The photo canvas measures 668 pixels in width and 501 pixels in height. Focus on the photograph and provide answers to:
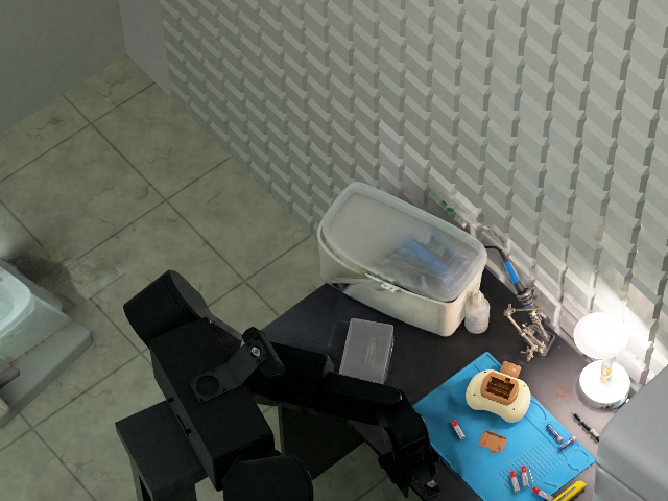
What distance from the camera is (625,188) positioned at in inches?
157.71

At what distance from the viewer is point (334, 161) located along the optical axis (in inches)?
197.88

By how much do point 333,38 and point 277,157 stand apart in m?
0.699

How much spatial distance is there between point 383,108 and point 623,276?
28.46 inches

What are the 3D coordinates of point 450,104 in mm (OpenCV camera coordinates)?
(231, -289, 4382)

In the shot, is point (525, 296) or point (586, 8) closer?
point (586, 8)

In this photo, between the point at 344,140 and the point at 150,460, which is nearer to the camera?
the point at 150,460

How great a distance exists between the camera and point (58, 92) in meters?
5.745

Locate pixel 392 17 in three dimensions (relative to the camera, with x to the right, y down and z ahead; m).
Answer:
(0.117, -0.462, 4.368)

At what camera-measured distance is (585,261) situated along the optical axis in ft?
14.136

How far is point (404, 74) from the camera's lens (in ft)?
14.755

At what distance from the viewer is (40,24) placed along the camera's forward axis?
550.3 cm

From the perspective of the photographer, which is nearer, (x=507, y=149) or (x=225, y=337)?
(x=225, y=337)

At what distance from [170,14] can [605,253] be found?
1553mm

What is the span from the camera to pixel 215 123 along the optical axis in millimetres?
5509

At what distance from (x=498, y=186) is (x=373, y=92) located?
1.311 ft

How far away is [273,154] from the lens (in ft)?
17.416
